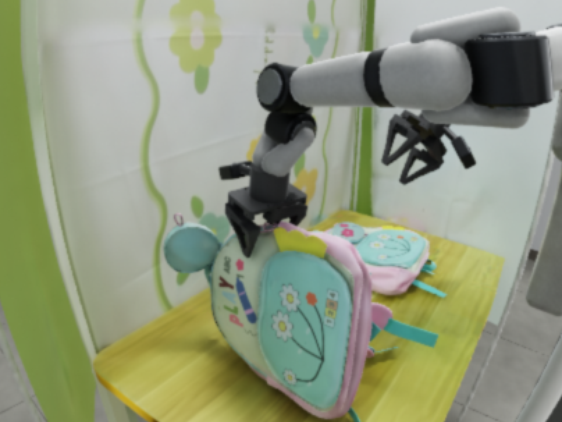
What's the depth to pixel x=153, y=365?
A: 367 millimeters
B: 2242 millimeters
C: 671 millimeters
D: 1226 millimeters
C
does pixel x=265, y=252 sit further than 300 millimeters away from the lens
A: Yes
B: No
A
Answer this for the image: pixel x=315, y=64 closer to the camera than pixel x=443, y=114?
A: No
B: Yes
A
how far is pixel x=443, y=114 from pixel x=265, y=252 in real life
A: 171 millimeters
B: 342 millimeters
B
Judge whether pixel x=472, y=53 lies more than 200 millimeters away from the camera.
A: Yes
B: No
A
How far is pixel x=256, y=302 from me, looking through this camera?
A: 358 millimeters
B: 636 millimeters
B
